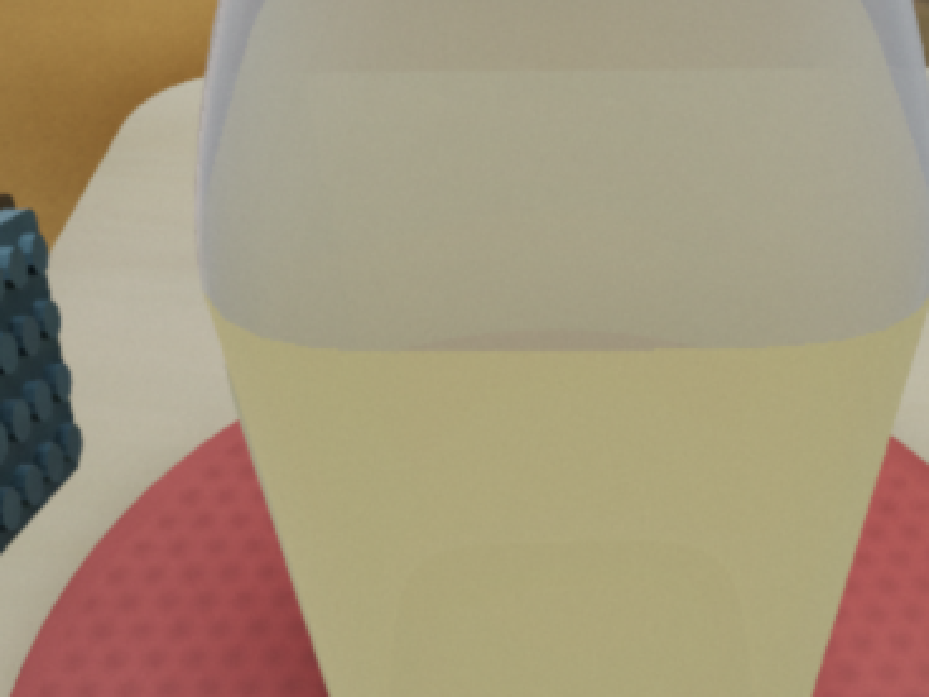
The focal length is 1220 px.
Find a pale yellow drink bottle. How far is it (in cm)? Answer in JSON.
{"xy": [536, 334], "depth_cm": 8.8}
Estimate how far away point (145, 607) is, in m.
0.211
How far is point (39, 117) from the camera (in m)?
0.819
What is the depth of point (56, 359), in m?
0.098
